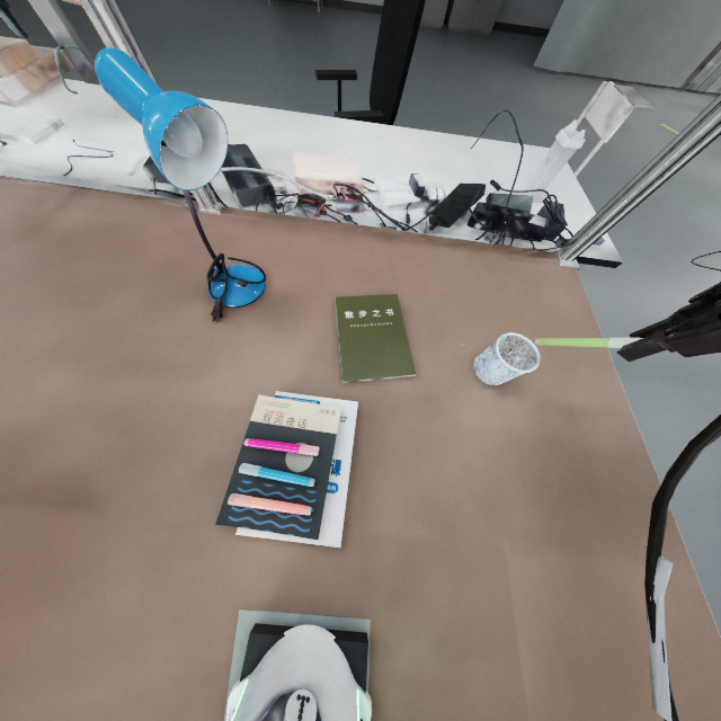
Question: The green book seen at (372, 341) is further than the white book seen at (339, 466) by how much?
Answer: approximately 138 mm

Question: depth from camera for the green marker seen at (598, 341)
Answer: approximately 343 mm

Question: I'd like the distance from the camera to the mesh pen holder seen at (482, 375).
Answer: approximately 511 mm

